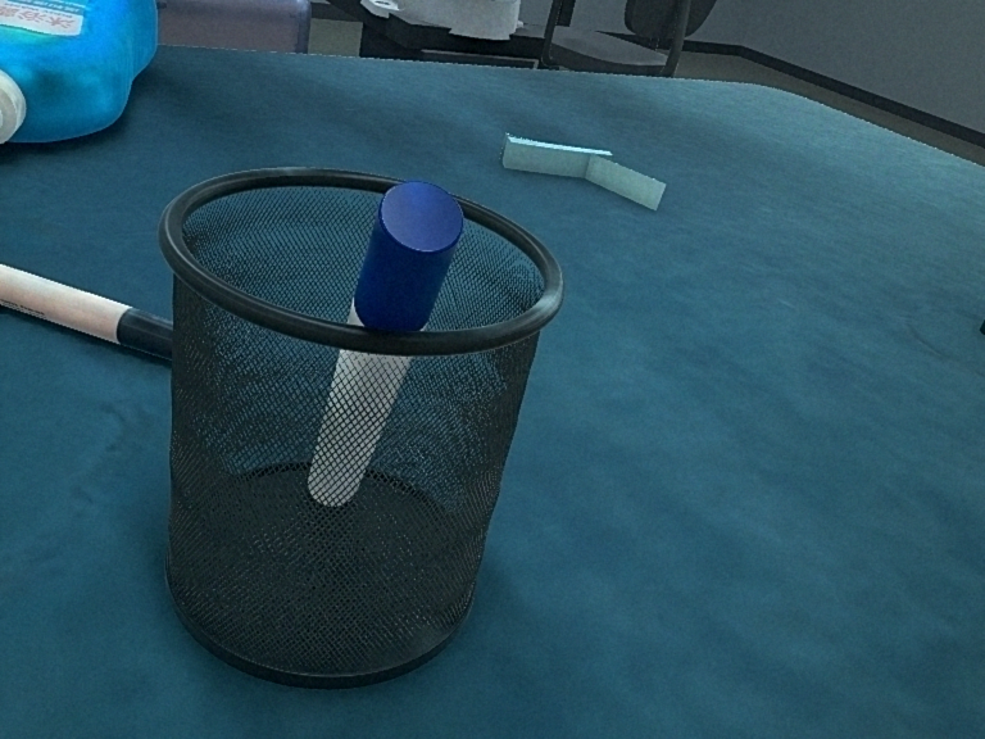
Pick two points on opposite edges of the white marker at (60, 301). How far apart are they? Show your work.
Actual size ≈ 1.4 cm
Opposite edges: (54, 321), (66, 286)
Size in the image = √((66 − 54)² + (321 − 286)²) = 37 px
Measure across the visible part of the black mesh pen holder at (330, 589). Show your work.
Actual size ≈ 7.6 cm
Opposite edges: (171, 429), (515, 429)
Size in the image = 515 − 171 = 344 px
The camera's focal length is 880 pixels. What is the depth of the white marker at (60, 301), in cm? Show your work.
Distance from the camera = focal length × actual size ÷ size in the image = 880 × 1.4 ÷ 37 = 33.3 cm
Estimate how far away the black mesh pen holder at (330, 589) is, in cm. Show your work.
Distance from the camera = focal length × actual size ÷ size in the image = 880 × 7.6 ÷ 344 = 19.4 cm
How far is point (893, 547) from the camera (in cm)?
31.3
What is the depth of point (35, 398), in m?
0.285
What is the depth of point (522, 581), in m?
0.259
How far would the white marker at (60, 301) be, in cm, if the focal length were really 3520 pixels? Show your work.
Distance from the camera = focal length × actual size ÷ size in the image = 3520 × 1.4 ÷ 37 = 133.2 cm
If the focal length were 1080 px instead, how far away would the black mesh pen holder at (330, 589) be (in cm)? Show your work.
Distance from the camera = focal length × actual size ÷ size in the image = 1080 × 7.6 ÷ 344 = 23.9 cm
